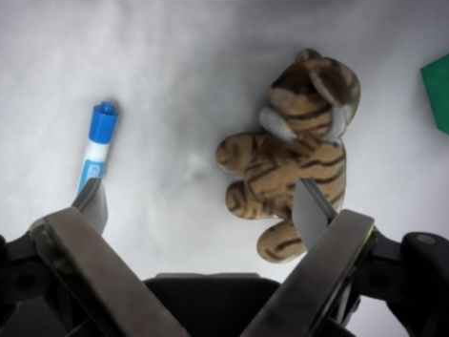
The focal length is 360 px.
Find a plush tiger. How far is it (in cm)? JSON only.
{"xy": [331, 102], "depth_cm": 20.1}
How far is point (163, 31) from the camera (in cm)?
24.4
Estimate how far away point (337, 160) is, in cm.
22.4
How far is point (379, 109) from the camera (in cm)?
26.9
